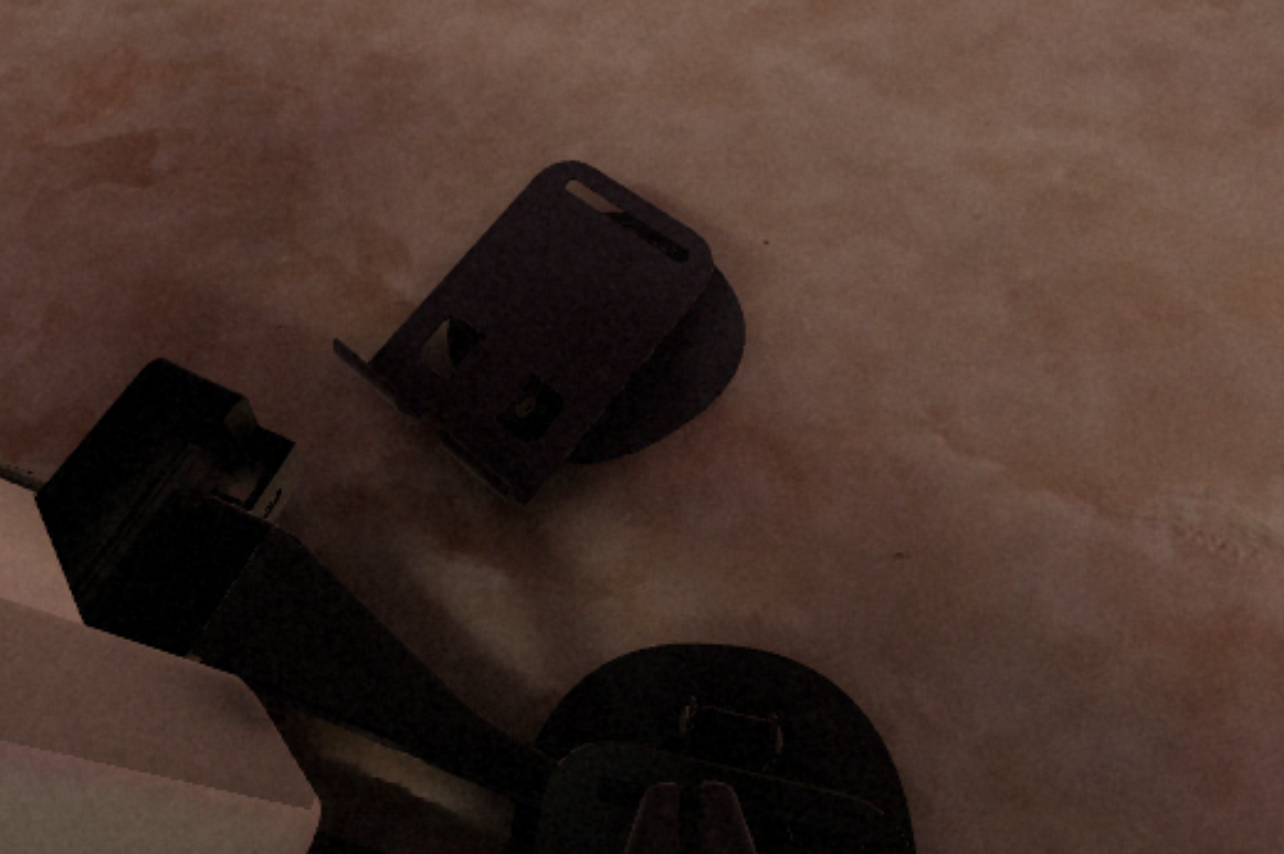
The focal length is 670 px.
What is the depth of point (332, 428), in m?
0.187
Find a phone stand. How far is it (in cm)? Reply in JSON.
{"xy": [630, 304], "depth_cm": 16.8}
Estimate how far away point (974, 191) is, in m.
0.217
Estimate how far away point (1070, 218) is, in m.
0.210
